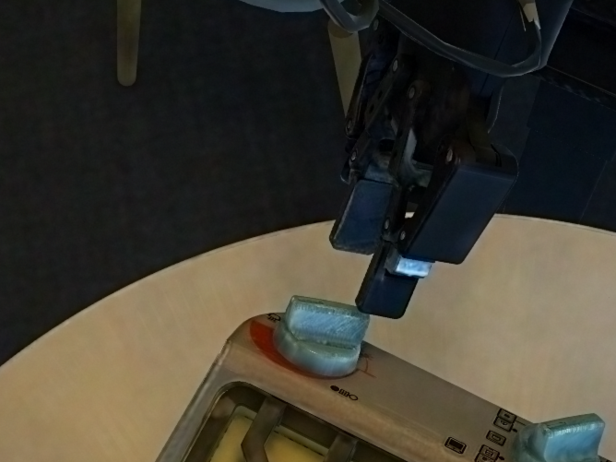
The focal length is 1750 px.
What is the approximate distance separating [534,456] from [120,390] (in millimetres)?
451

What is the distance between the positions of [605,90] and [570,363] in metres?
0.192

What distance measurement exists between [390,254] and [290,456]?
12.3cm

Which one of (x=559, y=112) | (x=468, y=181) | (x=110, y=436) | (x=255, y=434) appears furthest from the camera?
(x=559, y=112)

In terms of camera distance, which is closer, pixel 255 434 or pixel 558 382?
pixel 255 434

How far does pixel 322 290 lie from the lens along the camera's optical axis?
119.2cm

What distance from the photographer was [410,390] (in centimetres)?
81.2

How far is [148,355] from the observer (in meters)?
1.177

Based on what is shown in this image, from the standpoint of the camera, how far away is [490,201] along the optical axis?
69.6 cm

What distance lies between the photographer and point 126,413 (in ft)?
3.816

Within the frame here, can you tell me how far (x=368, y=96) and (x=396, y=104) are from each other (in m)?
0.039

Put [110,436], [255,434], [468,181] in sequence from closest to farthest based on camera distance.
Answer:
[468,181] < [255,434] < [110,436]

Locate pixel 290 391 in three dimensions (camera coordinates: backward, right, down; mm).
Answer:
(-788, -8, 72)

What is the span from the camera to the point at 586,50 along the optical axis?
1.221 m

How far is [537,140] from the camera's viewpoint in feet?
5.345

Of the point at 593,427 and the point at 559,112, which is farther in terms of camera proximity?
the point at 559,112

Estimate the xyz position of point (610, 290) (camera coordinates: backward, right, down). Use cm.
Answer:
(-118.9, 20.5, 4.0)

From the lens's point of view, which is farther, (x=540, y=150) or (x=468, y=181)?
(x=540, y=150)

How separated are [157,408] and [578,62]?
37.6 centimetres

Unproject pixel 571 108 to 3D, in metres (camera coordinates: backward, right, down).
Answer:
(-1.530, 0.229, -0.107)

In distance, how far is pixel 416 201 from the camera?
0.742 meters

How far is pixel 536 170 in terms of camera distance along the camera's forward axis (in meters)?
1.689

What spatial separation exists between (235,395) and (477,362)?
1.336 feet
